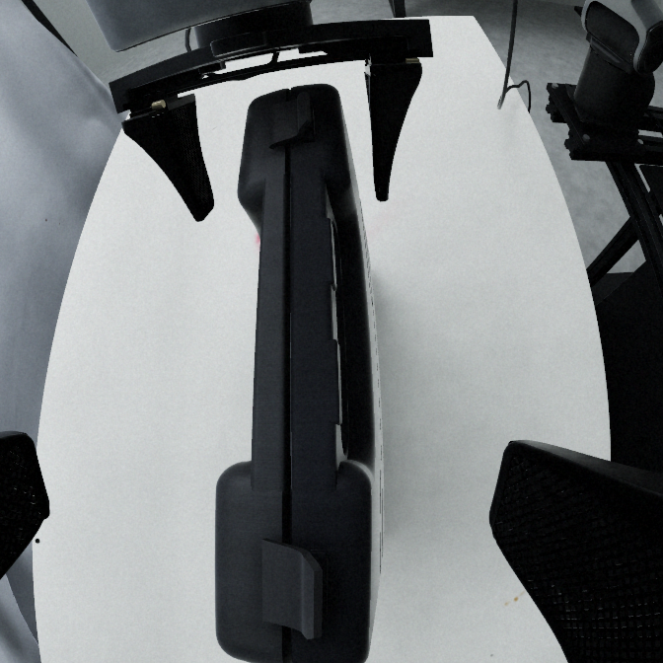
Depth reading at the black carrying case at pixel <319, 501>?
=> I'd say 11.1 centimeters.
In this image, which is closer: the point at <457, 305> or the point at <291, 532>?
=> Should be the point at <291, 532>.
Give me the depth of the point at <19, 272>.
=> Somewhere near 60.1 centimeters.
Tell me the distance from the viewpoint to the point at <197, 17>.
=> Maybe 7.7 centimeters.
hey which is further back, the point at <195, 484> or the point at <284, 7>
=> The point at <195, 484>.
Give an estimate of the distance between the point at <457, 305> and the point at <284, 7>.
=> About 29.1 centimeters.
